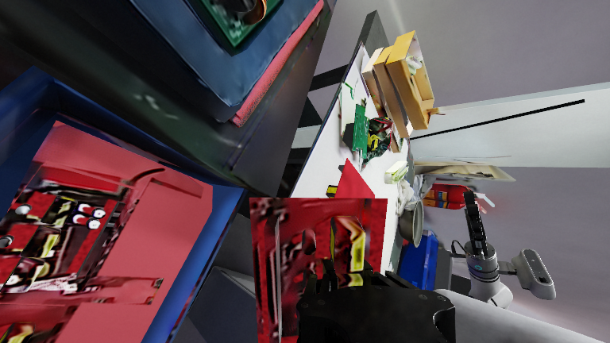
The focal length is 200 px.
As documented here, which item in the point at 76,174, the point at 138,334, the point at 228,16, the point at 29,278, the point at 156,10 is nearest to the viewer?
the point at 156,10

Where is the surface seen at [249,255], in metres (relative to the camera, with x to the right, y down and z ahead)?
(-0.232, 0.347, 0.823)

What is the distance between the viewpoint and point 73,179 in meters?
0.327

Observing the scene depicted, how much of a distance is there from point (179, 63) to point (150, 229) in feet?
1.097

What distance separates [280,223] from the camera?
183mm

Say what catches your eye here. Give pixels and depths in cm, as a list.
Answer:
- green rounded block (391, 176): 64.9 cm
- red populated boards (128, 294): 38.5 cm
- red circuit board (55, 250): 31.5 cm
- flat green circuit board (357, 132): 43.4 cm

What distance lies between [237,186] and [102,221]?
0.809 feet

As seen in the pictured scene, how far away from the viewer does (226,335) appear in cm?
51.2

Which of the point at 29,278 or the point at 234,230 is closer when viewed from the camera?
the point at 29,278

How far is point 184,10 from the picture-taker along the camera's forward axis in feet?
0.751

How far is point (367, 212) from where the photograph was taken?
180 millimetres

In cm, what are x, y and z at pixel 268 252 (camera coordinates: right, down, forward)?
(-3.0, 6.7, 16.5)

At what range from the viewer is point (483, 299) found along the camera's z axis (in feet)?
1.650

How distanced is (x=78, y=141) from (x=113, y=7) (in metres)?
0.238

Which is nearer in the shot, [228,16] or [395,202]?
[228,16]

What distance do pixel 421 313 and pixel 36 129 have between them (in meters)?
0.681

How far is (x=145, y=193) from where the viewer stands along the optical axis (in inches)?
15.79

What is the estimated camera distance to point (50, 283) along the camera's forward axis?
312 mm
